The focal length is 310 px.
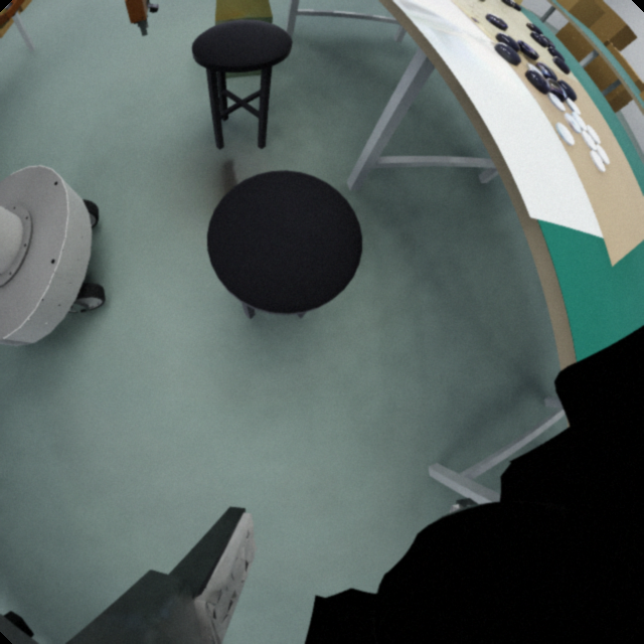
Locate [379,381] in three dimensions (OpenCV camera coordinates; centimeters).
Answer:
(19.8, 20.5, 102.7)

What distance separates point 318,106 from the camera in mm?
1138

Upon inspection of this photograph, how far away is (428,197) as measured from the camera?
1.172 m

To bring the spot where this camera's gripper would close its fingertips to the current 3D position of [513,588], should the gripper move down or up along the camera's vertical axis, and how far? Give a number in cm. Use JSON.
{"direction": "up", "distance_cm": 4.4}

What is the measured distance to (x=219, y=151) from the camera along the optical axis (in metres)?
1.023

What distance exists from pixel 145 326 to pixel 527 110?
3.744 ft

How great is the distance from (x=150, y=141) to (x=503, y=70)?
123.6 cm

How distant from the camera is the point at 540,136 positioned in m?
0.345

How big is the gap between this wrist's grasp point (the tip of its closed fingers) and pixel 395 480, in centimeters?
108.9

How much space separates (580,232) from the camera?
12.92 inches

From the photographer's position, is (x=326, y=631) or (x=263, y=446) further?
(x=263, y=446)

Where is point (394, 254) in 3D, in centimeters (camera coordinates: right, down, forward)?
(27.0, -25.2, 110.1)

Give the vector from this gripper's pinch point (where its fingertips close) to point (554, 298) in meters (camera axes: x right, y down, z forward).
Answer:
(0.290, -0.088, 0.247)

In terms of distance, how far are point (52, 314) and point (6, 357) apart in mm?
560

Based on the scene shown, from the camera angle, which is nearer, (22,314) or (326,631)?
(326,631)

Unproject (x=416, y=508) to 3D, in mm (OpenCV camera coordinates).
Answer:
(360, 715, 992)

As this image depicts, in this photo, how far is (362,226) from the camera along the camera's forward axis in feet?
3.577

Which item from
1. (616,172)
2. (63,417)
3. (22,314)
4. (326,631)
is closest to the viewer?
(326,631)

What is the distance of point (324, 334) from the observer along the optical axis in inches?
39.80

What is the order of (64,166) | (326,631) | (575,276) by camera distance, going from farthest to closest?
(64,166) → (575,276) → (326,631)

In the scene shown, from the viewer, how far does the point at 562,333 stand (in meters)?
0.313

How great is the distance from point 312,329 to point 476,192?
1018 mm

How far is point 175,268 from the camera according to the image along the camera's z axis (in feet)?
3.089

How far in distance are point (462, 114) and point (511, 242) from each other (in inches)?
31.22

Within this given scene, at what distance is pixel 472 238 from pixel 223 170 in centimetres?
105.3

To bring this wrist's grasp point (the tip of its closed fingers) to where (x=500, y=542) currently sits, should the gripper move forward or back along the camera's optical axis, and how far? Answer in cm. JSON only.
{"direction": "back", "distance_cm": 5.8}

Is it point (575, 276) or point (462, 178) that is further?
point (462, 178)
